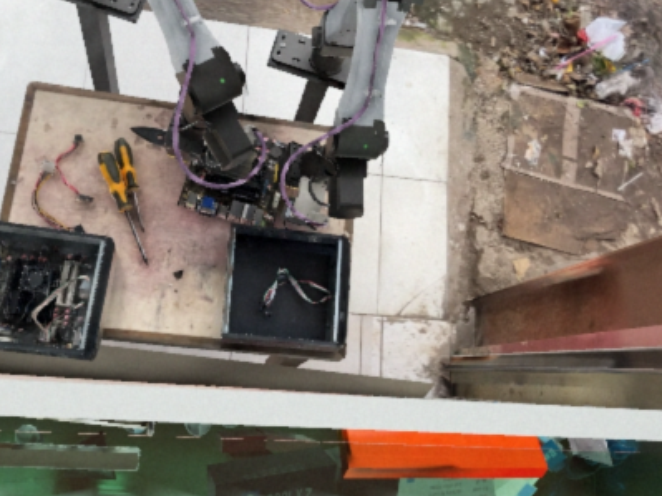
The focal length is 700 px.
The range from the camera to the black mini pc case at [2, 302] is 1090 mm.
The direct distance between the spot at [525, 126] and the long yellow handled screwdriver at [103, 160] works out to 1396 mm.
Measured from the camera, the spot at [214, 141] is 1006 mm away.
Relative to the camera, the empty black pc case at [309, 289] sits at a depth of 1207 mm.
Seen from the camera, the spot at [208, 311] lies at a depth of 1163 mm.
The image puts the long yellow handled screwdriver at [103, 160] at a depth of 1164 mm.
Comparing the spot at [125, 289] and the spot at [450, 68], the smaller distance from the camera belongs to the spot at [125, 289].
